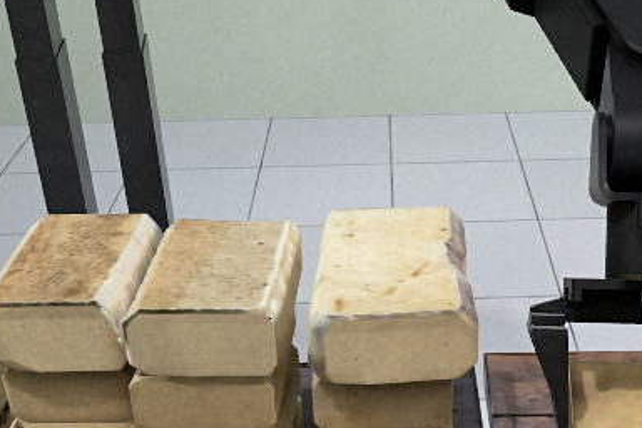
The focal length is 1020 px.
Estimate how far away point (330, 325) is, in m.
0.629
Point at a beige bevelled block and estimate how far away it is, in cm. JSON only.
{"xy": [191, 308], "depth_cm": 63.5}
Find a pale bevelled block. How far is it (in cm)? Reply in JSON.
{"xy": [393, 288], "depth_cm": 65.4}
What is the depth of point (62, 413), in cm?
69.2
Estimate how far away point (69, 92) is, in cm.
119.1
